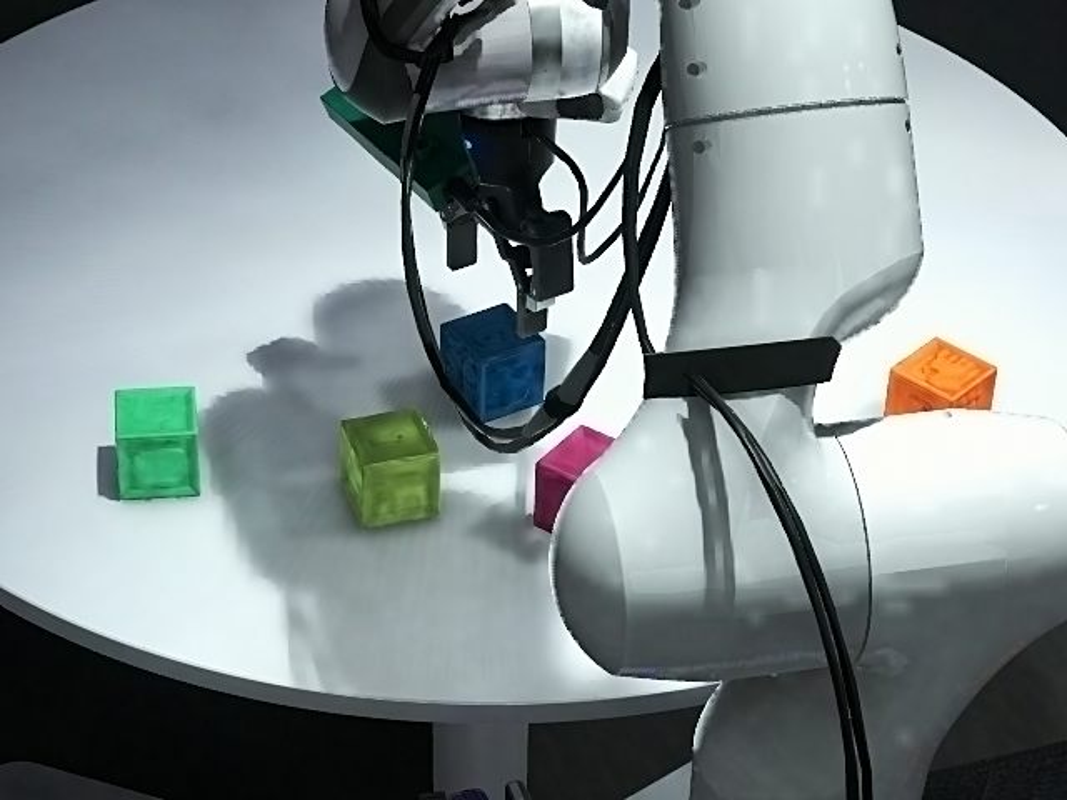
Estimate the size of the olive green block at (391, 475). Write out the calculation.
Physical size: about 7.4 cm
Opposite edges: (380, 413), (400, 523)
Apparent size = sqrt((400 - 380)^2 + (523 - 413)^2) = 112 px
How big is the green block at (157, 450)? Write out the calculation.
Physical size: about 7.4 cm
Opposite edges: (154, 388), (160, 498)
Apparent size = sqrt((160 - 154)^2 + (498 - 388)^2) = 110 px
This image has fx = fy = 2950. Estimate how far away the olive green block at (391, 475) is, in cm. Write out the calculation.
Depth = focal length * physical size / apparent size = 2950 * 7.4 / 112 = 194.9 cm
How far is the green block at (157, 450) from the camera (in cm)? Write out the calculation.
Depth = focal length * physical size / apparent size = 2950 * 7.4 / 110 = 198.5 cm
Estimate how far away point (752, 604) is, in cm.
127.1
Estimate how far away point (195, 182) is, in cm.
228.2
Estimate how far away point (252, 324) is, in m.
2.13
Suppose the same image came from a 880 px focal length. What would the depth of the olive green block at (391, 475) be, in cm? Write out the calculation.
Depth = focal length * physical size / apparent size = 880 * 7.4 / 112 = 58.1 cm
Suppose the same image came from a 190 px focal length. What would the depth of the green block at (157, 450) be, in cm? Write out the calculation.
Depth = focal length * physical size / apparent size = 190 * 7.4 / 110 = 12.8 cm
